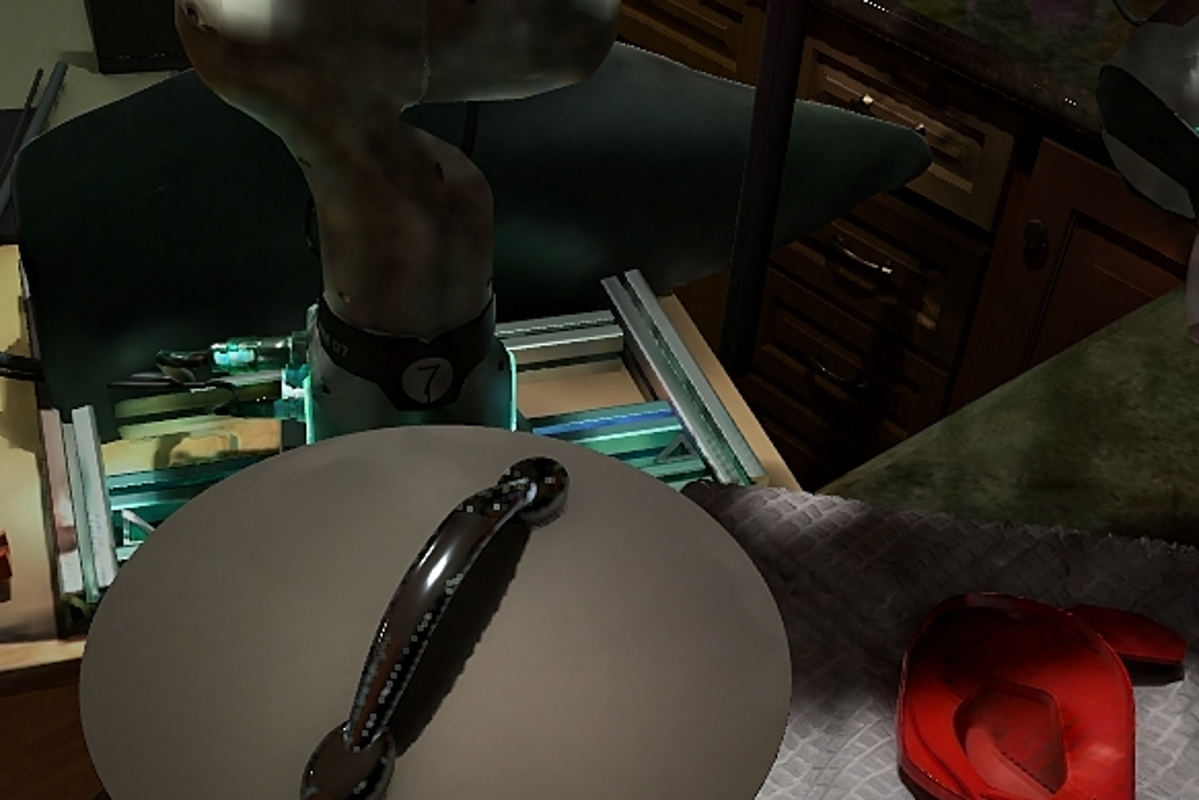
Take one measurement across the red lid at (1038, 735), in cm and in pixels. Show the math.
True span ≈ 12.5 cm
Opposite edges: (897, 714), (1135, 750)
Apparent span = √((1135 - 897)² + (750 - 714)²) = 241 px
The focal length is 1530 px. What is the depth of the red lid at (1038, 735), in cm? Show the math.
Depth = focal length · true span / apparent span = 1530 · 12.5 / 241 = 79.4 cm
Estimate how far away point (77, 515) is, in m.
1.06
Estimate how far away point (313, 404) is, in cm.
103.9
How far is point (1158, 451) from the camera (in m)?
1.05
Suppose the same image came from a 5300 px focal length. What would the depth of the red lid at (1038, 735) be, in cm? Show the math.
Depth = focal length · true span / apparent span = 5300 · 12.5 / 241 = 274.9 cm
